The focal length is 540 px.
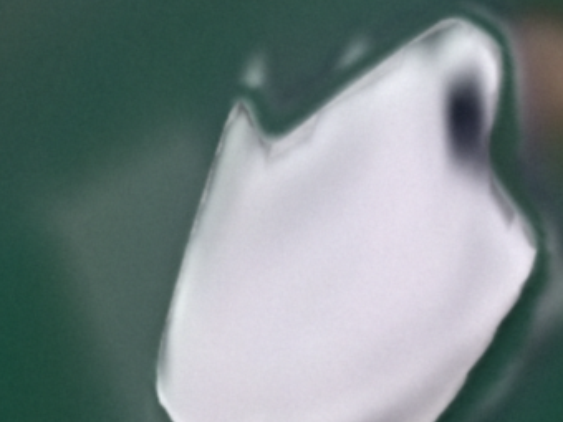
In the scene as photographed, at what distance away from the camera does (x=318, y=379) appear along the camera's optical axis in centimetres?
10.7

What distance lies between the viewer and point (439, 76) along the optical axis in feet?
0.45

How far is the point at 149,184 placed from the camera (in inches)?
5.64

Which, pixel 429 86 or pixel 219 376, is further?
pixel 429 86

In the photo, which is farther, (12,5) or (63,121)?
(12,5)

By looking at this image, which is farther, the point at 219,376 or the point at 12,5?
the point at 12,5

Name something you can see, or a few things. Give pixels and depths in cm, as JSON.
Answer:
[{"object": "white tissue", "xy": [355, 242], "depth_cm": 11.8}]

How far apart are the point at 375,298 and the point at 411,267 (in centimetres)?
1.1

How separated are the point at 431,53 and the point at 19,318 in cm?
13.4

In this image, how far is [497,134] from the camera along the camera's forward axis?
13.2cm

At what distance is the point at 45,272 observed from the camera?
0.14 meters

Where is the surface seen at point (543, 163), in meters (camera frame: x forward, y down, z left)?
(0.126, -0.014, -0.066)

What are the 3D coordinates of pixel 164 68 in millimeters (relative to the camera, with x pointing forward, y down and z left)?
(160, -44, 36)

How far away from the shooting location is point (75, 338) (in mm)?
129

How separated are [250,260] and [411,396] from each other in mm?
47

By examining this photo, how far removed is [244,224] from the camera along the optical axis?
127 mm

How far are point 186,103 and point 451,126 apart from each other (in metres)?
0.07

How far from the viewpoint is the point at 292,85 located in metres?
0.15
